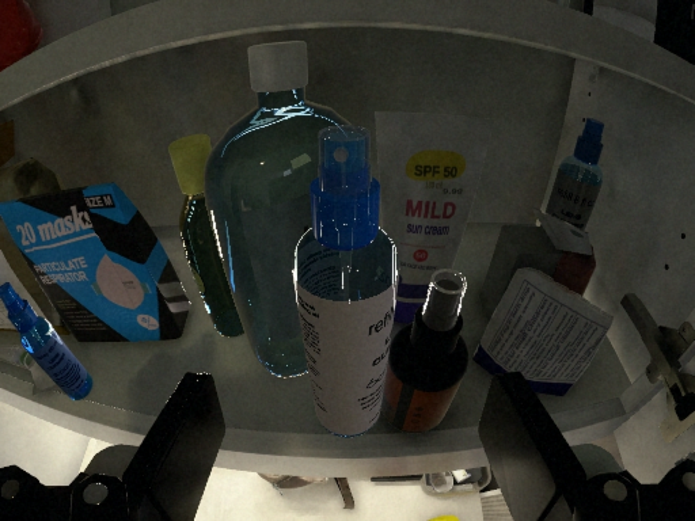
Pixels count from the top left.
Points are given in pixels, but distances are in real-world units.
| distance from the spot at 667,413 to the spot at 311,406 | 10.8 inches |
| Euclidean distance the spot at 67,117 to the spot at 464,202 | 19.6 inches |
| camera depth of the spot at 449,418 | 9.0 inches |
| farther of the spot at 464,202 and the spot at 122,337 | the spot at 122,337 |
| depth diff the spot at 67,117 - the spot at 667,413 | 6.7 inches |
